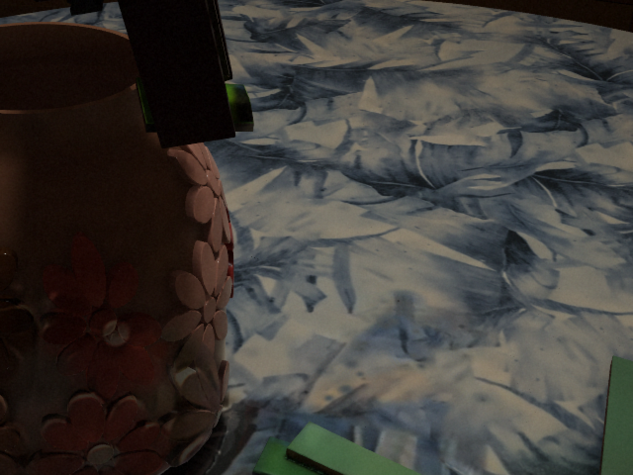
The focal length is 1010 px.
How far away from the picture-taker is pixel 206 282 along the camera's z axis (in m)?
0.424

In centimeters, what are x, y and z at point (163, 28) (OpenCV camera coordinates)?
(-4.3, -5.9, 28.6)

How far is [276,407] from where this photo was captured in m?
0.517

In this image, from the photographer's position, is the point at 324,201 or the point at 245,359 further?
the point at 324,201

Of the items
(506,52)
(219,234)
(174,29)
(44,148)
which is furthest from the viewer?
(506,52)

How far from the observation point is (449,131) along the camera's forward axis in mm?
812

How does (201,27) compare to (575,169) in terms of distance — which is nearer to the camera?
(201,27)

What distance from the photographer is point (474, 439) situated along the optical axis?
0.505 meters

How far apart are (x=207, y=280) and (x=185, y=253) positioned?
1.6 centimetres

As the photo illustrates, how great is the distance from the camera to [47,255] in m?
0.380

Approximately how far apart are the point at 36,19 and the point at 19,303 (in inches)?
26.08

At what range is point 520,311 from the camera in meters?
0.602

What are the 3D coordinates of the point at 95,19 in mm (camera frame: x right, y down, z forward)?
(-217, -214, 986)

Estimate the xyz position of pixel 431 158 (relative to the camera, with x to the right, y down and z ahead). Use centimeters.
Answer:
(8.8, -6.0, 76.8)

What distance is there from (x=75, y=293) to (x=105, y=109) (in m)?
0.071

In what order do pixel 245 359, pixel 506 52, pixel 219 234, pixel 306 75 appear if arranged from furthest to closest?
pixel 506 52
pixel 306 75
pixel 245 359
pixel 219 234

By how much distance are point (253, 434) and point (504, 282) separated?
209 mm

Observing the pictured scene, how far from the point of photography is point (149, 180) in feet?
1.310

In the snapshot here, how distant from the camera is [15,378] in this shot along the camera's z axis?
396 mm

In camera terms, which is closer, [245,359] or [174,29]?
[174,29]

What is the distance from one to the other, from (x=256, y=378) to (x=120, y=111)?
0.197 meters

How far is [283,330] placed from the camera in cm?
57.4

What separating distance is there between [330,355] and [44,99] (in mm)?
204
